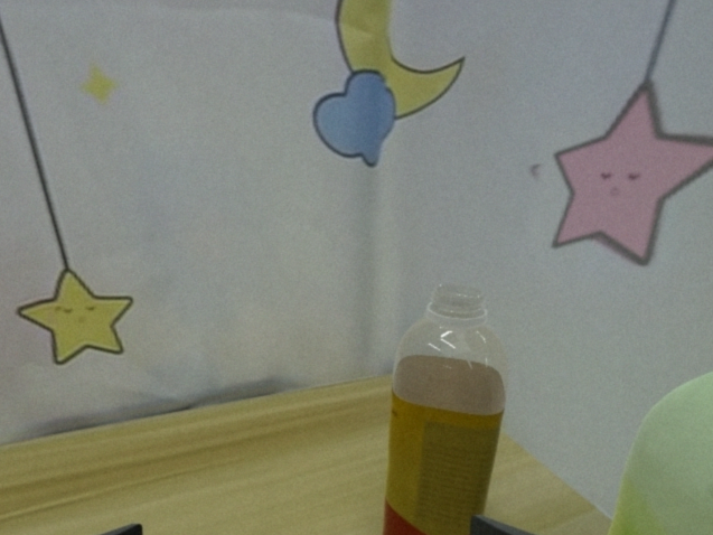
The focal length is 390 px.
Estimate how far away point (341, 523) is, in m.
0.270
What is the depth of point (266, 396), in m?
0.419
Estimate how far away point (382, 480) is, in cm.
30.6
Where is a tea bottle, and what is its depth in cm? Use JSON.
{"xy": [430, 500], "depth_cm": 21.0}
